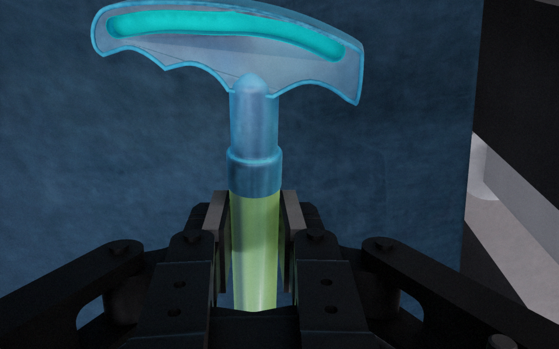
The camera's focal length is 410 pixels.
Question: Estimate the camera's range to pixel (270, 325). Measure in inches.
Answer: Pixel (270, 325) sits about 3.2 in away.

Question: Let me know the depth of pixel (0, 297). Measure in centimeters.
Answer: Roughly 29.4 cm from the viewpoint.

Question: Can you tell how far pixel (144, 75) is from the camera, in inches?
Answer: Estimated at 8.5 in.

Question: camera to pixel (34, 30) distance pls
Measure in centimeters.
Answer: It's roughly 20.3 cm from the lens.

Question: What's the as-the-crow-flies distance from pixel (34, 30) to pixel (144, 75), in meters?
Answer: The distance is about 0.056 m.

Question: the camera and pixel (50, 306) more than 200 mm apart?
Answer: no

